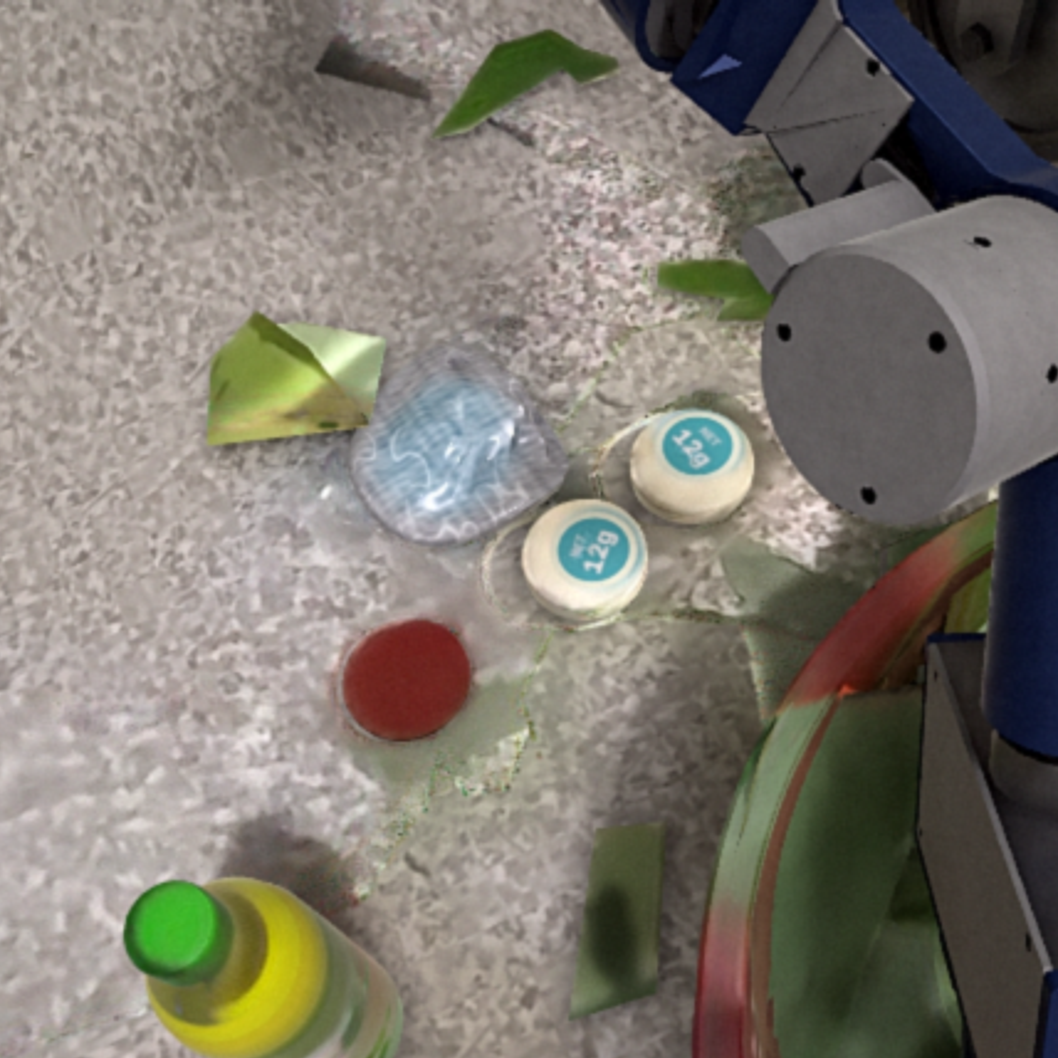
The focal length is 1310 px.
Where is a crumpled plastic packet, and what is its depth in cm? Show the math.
Position in the image: (414, 468)
Endpoints: (369, 511), (526, 393)
Apparent span = √((526 - 369)² + (511 - 393)²) = 196 px
Actual span ≈ 11.9 cm
Depth = focal length × actual span / apparent span = 1310 × 11.9 / 196 = 79.5 cm
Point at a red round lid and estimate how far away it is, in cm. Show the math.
Position in the image: (394, 673)
Endpoints: (360, 726), (452, 635)
Apparent span = √((452 - 360)² + (726 - 635)²) = 129 px
Actual span ≈ 7.2 cm
Depth = focal length × actual span / apparent span = 1310 × 7.2 / 129 = 73.1 cm
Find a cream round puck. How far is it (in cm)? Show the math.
Position in the image: (708, 446)
Endpoints: (630, 465), (753, 465)
Apparent span = 753 - 630 = 123 px
Actual span ≈ 7.0 cm
Depth = focal length × actual span / apparent span = 1310 × 7.0 / 123 = 74.6 cm
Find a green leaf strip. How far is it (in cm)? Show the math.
Position in the image: (614, 955)
Endpoints: (612, 1008), (638, 823)
Apparent span = √((638 - 612)² + (1008 - 823)²) = 187 px
Actual span ≈ 9.3 cm
Depth = focal length × actual span / apparent span = 1310 × 9.3 / 187 = 65.1 cm
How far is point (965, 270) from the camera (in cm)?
22.7
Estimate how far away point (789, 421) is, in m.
0.261
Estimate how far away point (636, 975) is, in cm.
64.4
